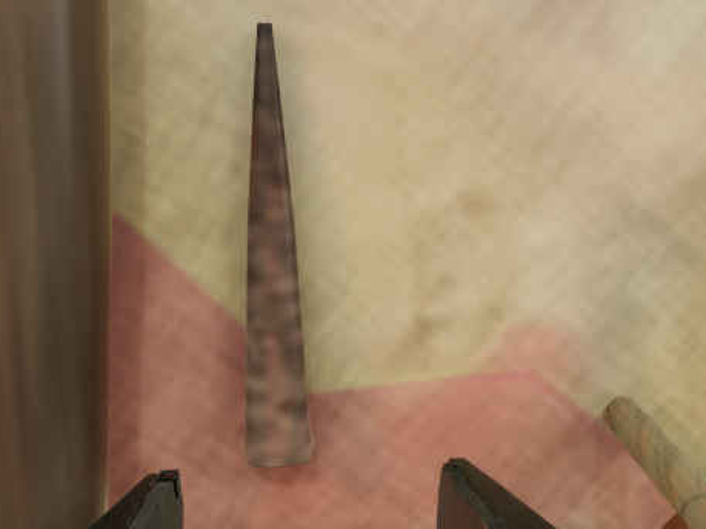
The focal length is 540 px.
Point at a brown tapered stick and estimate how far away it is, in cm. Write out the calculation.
Position in the image: (277, 359)
Edges: (278, 84), (278, 467)
Size in the image = 467 - 84 = 383 px
Real size ≈ 8.6 cm
Depth = focal length · real size / size in the image = 540 · 8.6 / 383 = 12.1 cm
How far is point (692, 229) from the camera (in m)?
0.135
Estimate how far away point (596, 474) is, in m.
0.145
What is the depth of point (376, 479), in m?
0.143
